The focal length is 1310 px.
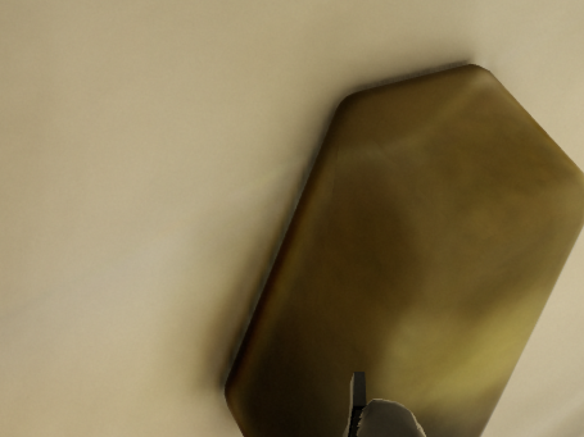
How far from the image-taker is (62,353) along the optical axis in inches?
8.89

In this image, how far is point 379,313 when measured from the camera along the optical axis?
8.78 inches

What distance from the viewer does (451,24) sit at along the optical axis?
0.239 meters

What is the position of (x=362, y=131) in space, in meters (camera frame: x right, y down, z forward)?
(0.012, -0.015, 0.225)

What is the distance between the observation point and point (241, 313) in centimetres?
25.7

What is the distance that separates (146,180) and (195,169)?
0.010m

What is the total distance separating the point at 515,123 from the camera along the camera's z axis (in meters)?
0.235

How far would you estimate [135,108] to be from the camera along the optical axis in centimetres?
19.7

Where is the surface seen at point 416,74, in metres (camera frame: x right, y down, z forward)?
(0.023, -0.026, 0.243)

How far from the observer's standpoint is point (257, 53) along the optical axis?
208 millimetres

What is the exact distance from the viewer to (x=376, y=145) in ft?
0.729

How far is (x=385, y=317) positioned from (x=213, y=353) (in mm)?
50

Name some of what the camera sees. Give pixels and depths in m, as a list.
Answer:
- dark yellow sponge (426,190): 0.214 m
